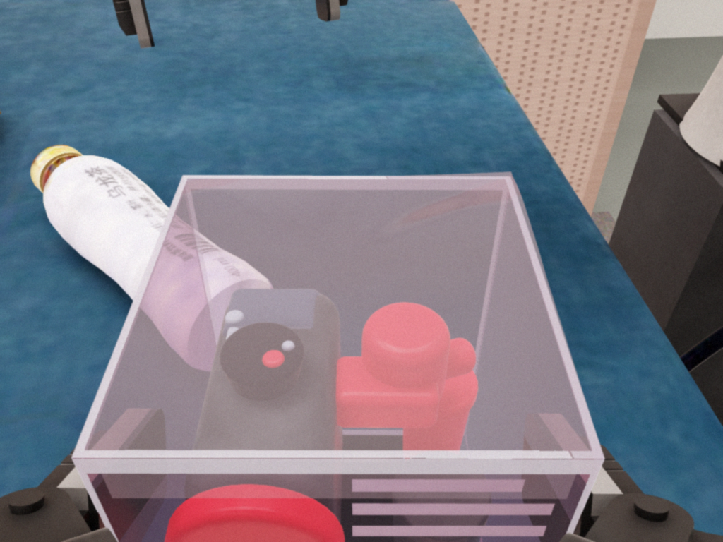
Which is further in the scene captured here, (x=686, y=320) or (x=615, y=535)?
(x=686, y=320)

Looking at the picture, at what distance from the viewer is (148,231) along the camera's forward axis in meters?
0.381

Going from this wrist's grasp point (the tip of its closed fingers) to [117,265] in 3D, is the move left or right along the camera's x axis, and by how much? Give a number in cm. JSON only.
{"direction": "left", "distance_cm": 14.0}

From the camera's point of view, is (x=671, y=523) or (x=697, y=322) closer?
(x=671, y=523)

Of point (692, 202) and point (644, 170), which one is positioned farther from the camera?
point (644, 170)

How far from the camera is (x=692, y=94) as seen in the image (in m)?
0.634

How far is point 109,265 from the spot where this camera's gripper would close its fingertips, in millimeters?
288

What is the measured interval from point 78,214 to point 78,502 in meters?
0.333

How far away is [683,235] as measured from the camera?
0.588 meters

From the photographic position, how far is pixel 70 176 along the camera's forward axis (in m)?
0.420

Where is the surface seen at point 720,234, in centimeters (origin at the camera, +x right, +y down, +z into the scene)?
(30.4, -3.1, 55.3)

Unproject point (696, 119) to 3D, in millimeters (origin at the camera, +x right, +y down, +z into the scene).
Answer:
(292, -132, 569)

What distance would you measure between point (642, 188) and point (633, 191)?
1.8cm

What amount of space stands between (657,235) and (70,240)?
520 mm

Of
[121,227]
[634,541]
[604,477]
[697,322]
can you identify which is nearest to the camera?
[634,541]

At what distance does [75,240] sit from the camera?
16.20 inches

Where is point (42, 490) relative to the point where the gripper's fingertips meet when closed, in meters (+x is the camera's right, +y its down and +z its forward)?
(-0.047, -0.005, -0.045)

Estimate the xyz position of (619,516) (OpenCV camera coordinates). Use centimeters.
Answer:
(3.9, 3.7, 9.9)

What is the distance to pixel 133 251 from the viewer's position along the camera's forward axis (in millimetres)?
376

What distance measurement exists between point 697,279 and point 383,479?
1.870 ft

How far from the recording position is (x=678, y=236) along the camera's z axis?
23.51 inches

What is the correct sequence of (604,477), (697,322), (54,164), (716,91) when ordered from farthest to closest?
(697,322) → (716,91) → (54,164) → (604,477)

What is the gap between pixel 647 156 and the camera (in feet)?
2.115

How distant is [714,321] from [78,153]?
1.906 feet

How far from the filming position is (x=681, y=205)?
0.589m

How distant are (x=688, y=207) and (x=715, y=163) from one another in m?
0.046

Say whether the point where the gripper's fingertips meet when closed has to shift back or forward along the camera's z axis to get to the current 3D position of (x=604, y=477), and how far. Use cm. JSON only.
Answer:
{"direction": "back", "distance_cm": 3.6}
